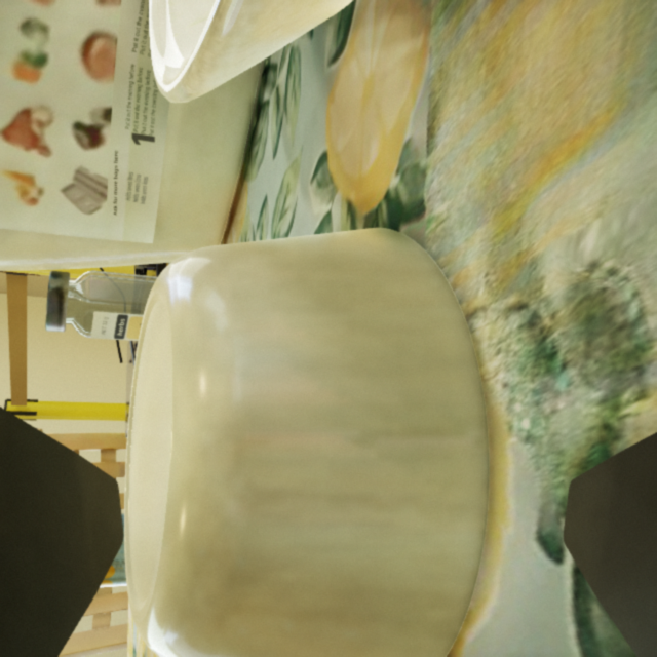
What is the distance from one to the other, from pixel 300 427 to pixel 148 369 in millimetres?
77

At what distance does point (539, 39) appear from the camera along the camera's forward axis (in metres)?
0.135

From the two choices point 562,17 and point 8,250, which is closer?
point 562,17

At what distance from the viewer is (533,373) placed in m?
0.128

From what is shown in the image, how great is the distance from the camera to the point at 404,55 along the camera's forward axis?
0.628 ft

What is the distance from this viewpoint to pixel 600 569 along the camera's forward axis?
0.294ft

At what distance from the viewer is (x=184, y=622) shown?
0.137 meters

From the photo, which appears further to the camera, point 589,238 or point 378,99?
point 378,99

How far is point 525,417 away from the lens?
129 mm

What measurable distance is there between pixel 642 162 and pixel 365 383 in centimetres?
6.9

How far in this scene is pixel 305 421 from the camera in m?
0.133

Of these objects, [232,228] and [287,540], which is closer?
[287,540]

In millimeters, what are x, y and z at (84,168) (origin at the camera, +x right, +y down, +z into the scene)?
(-130, -85, 326)

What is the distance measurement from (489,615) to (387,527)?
1.18 inches

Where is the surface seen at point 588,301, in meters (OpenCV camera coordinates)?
(0.049, -0.005, 0.116)

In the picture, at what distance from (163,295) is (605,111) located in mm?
113

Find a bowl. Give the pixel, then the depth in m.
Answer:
(375, 543), 0.133 m

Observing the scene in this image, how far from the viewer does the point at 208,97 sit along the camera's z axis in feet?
1.079
